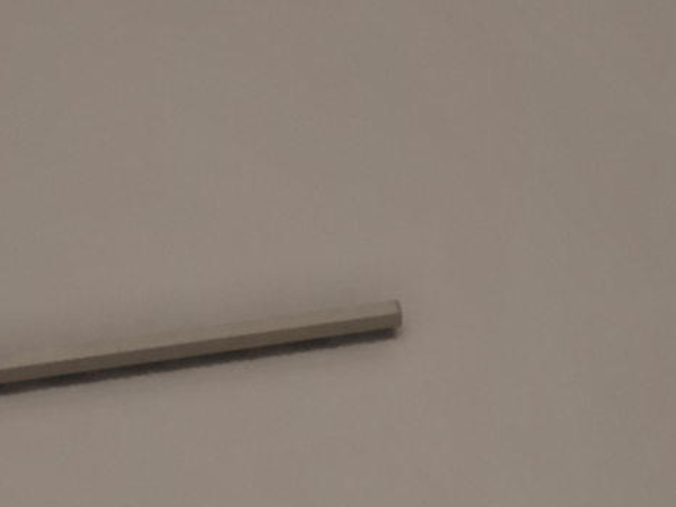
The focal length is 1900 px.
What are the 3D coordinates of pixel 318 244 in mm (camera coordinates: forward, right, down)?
(166, -2, -1)

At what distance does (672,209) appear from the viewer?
0.565ft

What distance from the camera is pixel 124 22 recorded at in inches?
6.94

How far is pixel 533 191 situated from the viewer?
0.171 metres

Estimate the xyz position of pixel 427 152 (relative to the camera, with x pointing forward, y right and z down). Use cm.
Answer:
(17.2, 0.8, -0.9)

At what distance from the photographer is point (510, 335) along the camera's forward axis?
0.163 meters

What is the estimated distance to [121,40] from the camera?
0.575 ft

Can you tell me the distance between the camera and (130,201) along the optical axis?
16.6 centimetres

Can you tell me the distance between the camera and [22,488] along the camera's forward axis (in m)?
0.150

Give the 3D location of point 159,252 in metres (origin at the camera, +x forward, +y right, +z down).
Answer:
(0.163, -0.015, 0.000)

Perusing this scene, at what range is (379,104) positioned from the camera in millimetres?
175

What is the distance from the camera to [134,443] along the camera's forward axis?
15.3cm
